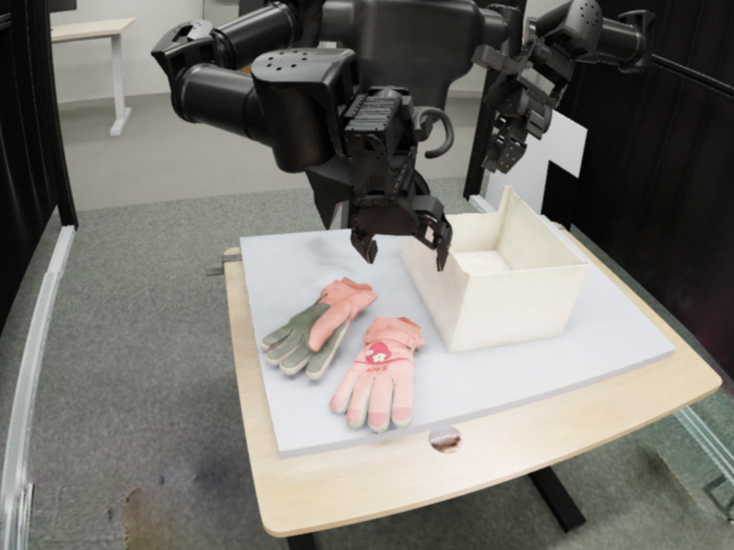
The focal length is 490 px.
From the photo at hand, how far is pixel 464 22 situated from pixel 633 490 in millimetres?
1307

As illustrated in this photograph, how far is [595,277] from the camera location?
3.070 ft

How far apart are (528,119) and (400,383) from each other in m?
0.47

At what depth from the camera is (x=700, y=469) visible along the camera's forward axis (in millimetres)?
1220

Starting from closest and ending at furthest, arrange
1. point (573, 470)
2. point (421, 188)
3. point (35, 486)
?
point (421, 188)
point (35, 486)
point (573, 470)

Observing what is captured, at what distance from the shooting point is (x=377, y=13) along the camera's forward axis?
811 mm

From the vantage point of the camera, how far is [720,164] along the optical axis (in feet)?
4.19

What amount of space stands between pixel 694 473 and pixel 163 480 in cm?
154.4

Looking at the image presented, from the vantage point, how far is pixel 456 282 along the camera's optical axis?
2.259ft

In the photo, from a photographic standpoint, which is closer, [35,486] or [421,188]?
[421,188]

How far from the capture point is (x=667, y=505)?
3.706 ft

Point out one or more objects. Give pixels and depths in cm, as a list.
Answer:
- white open storage box (473,299): 67.2 cm

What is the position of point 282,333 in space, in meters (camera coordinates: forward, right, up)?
(0.710, -0.123, -0.085)

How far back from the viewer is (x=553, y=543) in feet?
3.50

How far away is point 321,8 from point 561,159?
1439 mm

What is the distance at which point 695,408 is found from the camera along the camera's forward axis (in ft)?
4.70

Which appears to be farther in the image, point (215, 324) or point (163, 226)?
point (163, 226)

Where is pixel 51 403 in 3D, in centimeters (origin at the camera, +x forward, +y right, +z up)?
(126.8, -96.9, -40.4)
